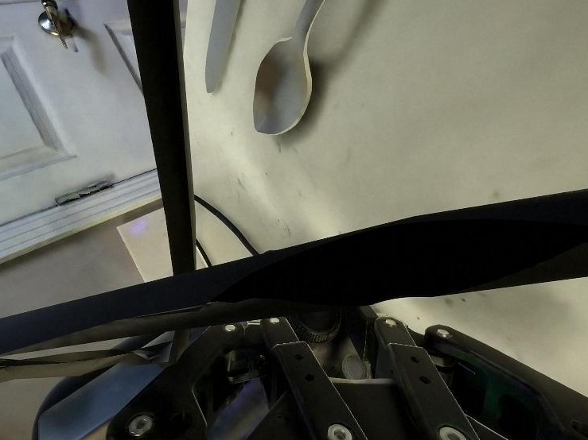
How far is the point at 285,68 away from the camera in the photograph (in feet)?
0.491

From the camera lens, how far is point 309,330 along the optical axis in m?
0.152

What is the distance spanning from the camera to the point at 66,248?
460 mm

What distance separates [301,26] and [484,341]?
15.8 cm

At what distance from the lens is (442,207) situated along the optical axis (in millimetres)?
125

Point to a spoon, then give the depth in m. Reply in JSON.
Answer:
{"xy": [279, 69], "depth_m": 0.152}

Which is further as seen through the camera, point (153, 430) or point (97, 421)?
point (97, 421)

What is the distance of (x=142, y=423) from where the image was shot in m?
0.066

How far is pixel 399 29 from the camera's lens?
10.7 cm

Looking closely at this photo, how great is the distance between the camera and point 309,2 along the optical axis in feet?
0.359

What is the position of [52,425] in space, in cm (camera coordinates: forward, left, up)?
(11.8, 11.4, -9.7)

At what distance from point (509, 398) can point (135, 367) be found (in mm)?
161

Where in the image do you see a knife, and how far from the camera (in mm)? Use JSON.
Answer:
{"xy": [218, 54], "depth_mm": 190}

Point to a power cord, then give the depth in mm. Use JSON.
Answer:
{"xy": [230, 224], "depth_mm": 315}

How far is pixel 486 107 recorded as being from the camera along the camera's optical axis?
9.9 centimetres

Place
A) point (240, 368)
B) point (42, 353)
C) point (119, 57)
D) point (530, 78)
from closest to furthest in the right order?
point (530, 78), point (240, 368), point (42, 353), point (119, 57)

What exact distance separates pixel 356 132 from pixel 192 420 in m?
0.129

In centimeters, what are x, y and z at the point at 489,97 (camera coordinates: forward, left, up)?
(9.7, -6.0, 3.9)

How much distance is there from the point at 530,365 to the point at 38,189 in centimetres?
67.4

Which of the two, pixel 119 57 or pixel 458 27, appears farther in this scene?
pixel 119 57
